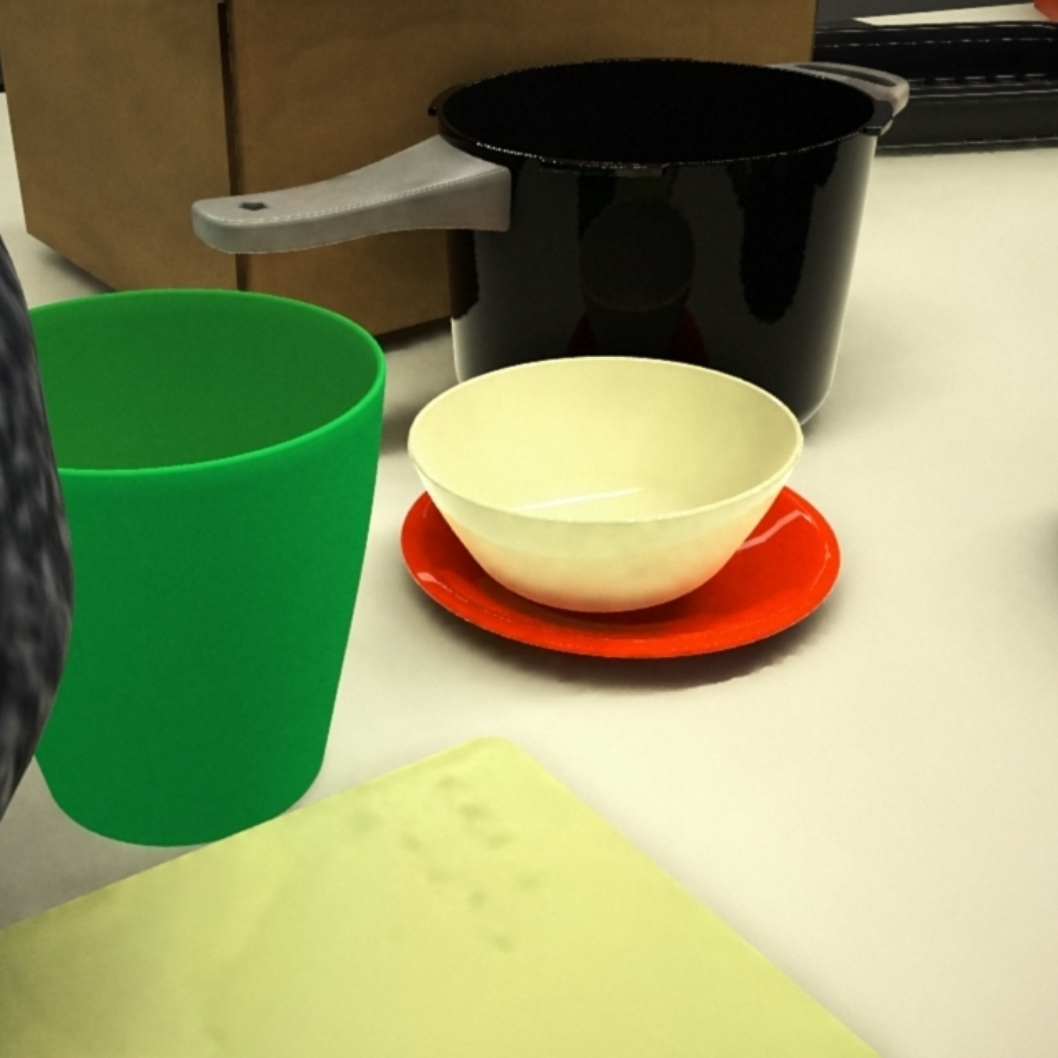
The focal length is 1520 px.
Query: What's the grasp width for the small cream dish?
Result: 7.2 cm
